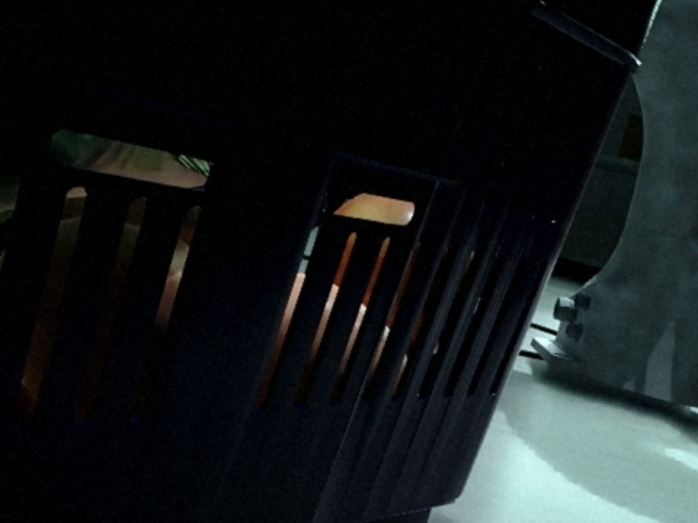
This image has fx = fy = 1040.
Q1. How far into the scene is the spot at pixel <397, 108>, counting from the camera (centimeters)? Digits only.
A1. 27.2

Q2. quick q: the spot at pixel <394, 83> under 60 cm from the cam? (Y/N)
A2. Y

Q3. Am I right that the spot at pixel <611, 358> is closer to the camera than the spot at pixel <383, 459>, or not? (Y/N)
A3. N

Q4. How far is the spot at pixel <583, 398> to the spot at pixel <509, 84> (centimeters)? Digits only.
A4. 64.6

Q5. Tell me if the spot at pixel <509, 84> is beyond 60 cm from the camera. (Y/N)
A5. N

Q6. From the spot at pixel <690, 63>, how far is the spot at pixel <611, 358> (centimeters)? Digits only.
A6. 26.4

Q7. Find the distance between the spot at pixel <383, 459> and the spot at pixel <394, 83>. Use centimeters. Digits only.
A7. 12.1

